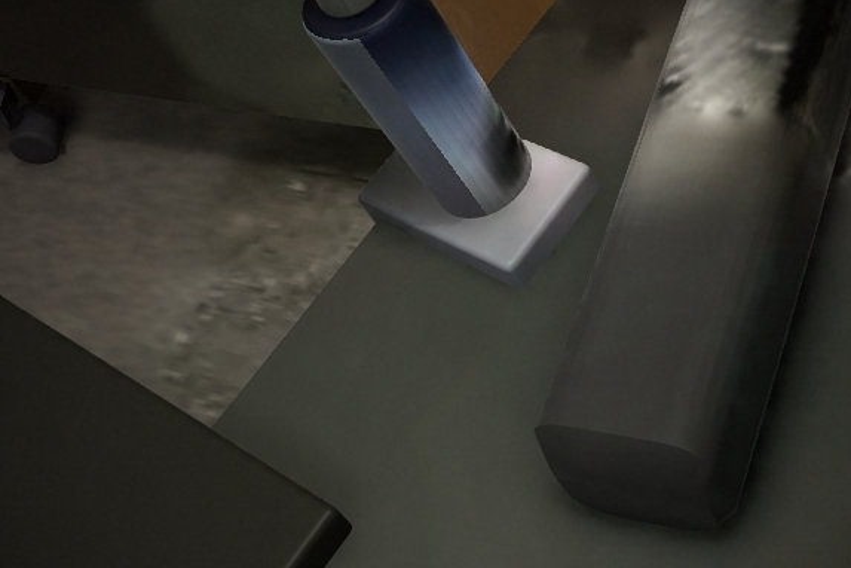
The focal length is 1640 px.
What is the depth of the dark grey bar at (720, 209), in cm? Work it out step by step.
Actual size ≈ 4.4 cm
Endpoints: (623, 179), (813, 238)
Apparent size = √((813 - 623)² + (238 - 179)²) = 199 px
Distance = focal length · actual size / apparent size = 1640 · 4.4 / 199 = 36.3 cm
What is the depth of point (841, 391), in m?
0.353
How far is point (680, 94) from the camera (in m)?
0.366
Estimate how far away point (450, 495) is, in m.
0.368
